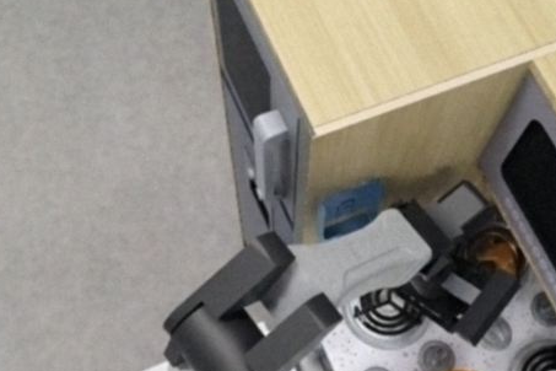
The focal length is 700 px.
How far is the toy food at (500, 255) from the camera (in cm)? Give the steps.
True span: about 5.7 cm
Edges: (481, 245), (515, 264)
Span in pixels = sqrt((515 - 481)^2 + (264 - 245)^2) = 39 px
Distance from the camera = focal length * true span / span in pixels = 700 * 5.7 / 39 = 102.3 cm
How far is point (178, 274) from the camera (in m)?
1.637
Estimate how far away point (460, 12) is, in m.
0.665
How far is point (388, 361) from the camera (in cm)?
99.2
